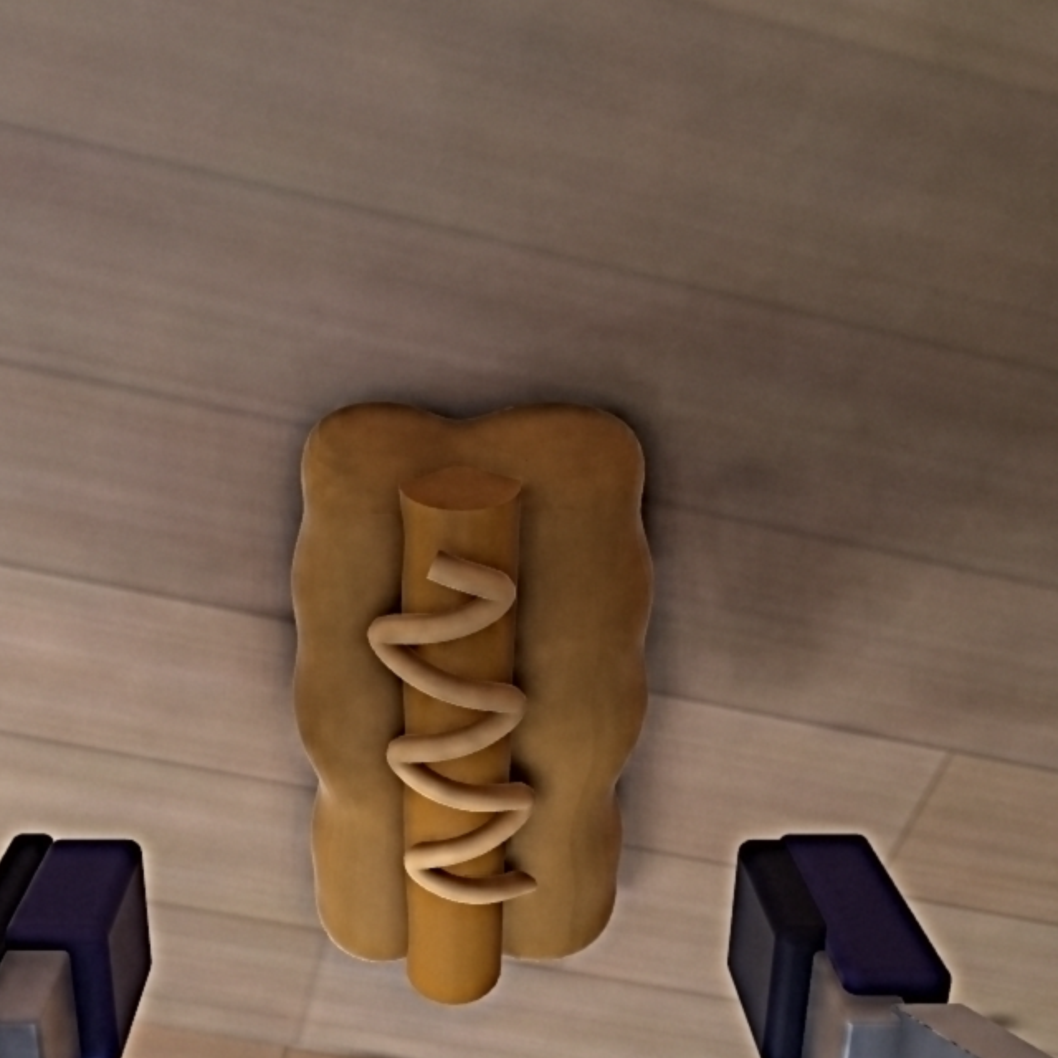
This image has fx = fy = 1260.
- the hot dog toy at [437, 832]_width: 5.3cm
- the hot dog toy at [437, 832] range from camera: 18.4cm
